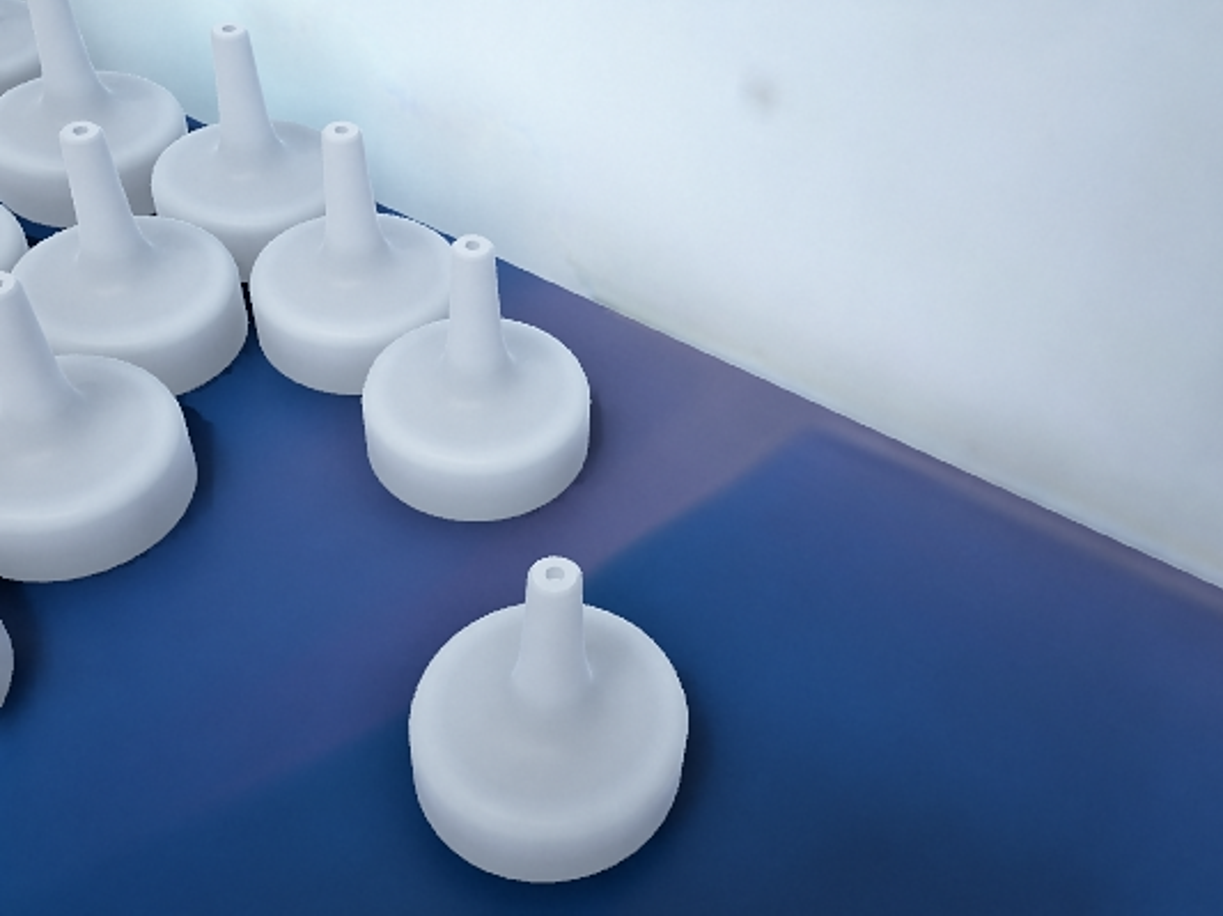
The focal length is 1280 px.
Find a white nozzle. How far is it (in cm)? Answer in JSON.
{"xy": [549, 694], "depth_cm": 13.9}
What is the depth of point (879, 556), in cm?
18.5
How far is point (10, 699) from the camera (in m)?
0.154
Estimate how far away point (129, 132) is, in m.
0.213
